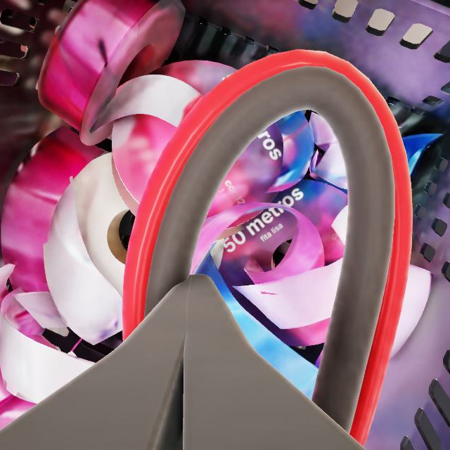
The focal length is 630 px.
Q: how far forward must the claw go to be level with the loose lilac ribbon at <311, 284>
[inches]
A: 8.4 in
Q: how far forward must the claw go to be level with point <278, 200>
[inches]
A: 10.1 in
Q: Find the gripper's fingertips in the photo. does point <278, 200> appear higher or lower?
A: higher
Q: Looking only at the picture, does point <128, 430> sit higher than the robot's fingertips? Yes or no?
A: no
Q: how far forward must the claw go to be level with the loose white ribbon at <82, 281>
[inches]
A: 8.9 in
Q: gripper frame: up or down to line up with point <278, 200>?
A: down
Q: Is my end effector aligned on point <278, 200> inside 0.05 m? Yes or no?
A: no
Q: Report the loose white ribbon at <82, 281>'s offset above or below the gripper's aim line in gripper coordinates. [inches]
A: 6.3 in down
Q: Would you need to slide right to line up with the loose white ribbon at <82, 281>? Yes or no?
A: no
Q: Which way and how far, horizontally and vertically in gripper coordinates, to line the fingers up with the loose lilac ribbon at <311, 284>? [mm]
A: 56 mm to the right, 152 mm down
